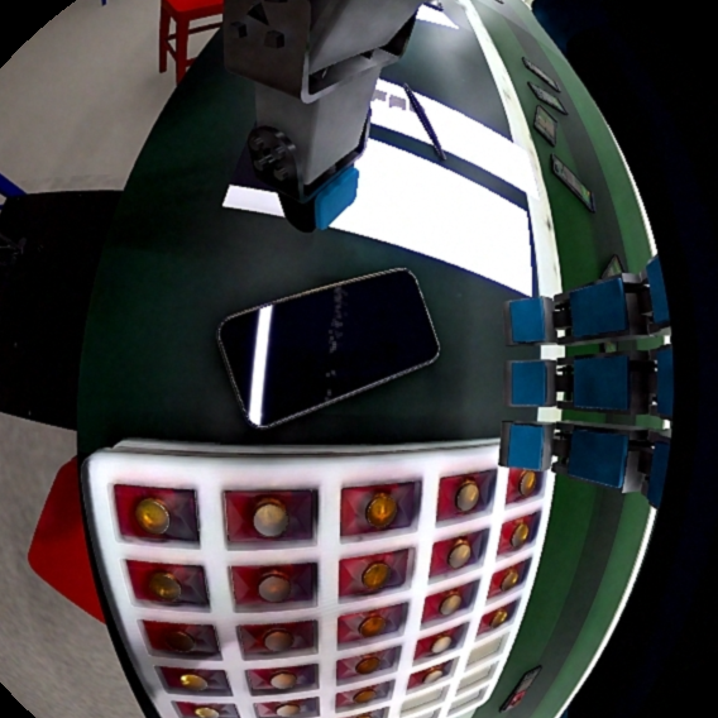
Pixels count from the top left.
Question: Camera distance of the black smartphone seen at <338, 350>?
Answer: 0.218 m.

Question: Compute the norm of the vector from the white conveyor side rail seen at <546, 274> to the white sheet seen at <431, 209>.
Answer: 0.167 m.

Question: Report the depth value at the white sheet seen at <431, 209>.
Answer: 0.269 m.

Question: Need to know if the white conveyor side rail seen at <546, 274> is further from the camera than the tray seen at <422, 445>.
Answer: Yes.

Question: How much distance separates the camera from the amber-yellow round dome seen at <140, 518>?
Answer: 0.132 m.

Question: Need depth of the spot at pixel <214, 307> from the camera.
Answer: 0.201 m.

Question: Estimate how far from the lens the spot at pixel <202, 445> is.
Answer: 0.184 m.

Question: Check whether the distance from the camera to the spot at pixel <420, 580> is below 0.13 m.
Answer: No.

